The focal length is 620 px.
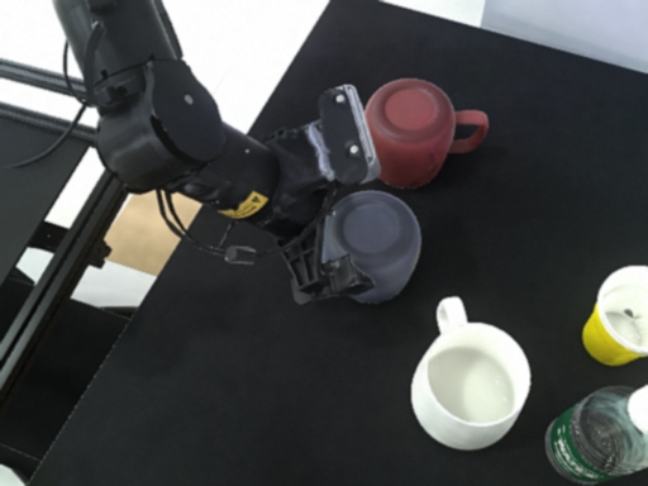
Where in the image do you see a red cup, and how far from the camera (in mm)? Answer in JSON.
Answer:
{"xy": [425, 123], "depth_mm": 600}

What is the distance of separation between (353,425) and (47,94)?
5.108 ft

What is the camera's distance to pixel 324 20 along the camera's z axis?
0.788 m

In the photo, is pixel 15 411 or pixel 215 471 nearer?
pixel 215 471

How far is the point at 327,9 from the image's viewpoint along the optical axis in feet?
2.613

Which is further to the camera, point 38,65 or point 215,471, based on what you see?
point 38,65

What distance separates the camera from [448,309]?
52.5cm

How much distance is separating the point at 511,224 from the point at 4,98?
1.618m

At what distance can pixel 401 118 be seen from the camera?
604mm

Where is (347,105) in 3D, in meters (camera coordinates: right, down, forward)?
(0.017, -0.098, 0.441)

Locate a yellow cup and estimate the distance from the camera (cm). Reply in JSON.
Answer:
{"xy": [613, 353], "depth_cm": 53.9}

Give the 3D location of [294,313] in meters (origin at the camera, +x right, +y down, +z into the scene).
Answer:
(-0.030, 0.070, 0.616)

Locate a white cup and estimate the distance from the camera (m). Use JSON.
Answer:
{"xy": [490, 387], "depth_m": 0.540}

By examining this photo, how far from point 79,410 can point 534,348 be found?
1.425ft

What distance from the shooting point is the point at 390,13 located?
2.579 ft

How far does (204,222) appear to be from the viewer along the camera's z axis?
0.669 m

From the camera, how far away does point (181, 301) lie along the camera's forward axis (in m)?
0.629

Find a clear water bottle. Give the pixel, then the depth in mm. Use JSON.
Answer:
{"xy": [614, 427], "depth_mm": 413}

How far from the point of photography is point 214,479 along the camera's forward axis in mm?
551

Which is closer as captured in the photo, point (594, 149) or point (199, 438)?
point (199, 438)

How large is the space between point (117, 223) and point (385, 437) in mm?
1167
